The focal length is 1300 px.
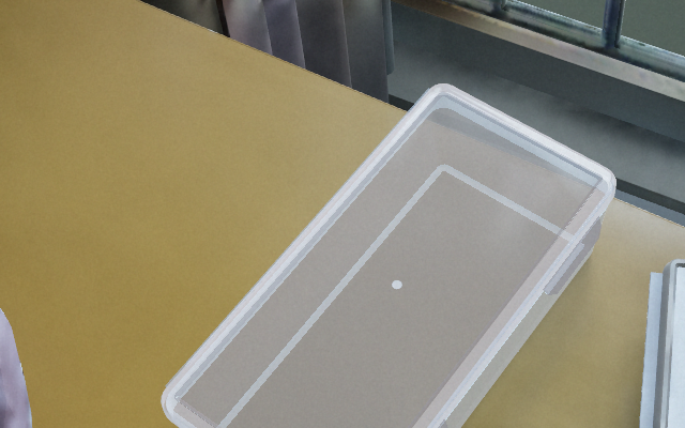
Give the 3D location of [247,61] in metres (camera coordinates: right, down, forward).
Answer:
(-0.048, -0.077, 0.655)

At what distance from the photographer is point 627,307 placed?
0.56m

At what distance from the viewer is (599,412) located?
1.767ft

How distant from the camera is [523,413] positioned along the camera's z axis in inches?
21.29

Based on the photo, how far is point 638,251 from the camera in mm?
579

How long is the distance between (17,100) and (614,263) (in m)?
0.30

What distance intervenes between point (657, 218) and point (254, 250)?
0.18m

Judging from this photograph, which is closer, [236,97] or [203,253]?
[203,253]

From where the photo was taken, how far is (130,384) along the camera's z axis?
1.843 ft

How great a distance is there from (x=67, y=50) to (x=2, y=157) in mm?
71

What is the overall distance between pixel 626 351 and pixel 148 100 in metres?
0.26

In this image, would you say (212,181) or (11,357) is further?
(212,181)

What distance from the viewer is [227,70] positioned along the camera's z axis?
25.71 inches

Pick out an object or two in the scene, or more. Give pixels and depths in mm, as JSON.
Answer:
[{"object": "clear plastic box", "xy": [473, 266], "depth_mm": 515}]

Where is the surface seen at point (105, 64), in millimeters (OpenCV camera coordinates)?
(-121, -76, 661)

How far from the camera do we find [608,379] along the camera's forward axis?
546mm

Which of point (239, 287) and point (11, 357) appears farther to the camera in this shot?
point (239, 287)

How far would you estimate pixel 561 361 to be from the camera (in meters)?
0.55
